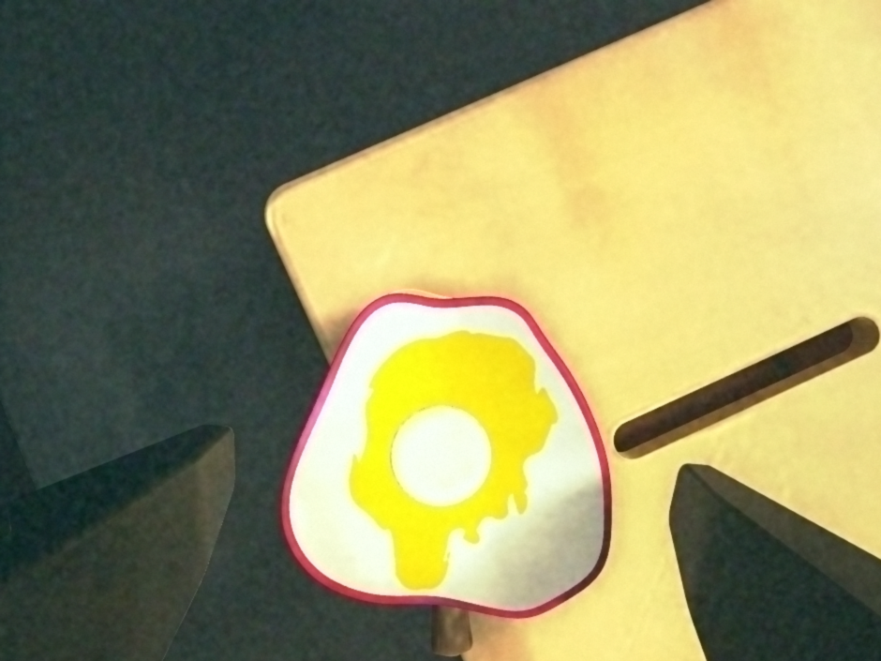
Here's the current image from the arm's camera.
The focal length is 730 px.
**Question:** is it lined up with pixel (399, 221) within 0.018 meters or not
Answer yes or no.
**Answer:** No.

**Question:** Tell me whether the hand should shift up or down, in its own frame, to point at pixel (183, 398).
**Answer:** Down.

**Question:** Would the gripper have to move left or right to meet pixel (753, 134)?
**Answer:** Right.

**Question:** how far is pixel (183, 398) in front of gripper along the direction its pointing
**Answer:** 14 centimeters.

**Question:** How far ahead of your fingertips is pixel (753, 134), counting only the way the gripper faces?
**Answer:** 6 centimeters.

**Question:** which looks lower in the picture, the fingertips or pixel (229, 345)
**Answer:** The fingertips are lower in the picture.

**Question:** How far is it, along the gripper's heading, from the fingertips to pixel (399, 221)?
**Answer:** 5 centimeters.

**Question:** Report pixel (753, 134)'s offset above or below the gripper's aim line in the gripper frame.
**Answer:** Up by 5 centimeters.

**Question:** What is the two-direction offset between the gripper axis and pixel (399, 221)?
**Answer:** Left by 1 centimeter / up by 3 centimeters.

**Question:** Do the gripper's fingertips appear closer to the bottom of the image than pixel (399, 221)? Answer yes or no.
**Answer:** Yes.

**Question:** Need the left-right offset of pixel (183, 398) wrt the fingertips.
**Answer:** Left by 10 centimeters.

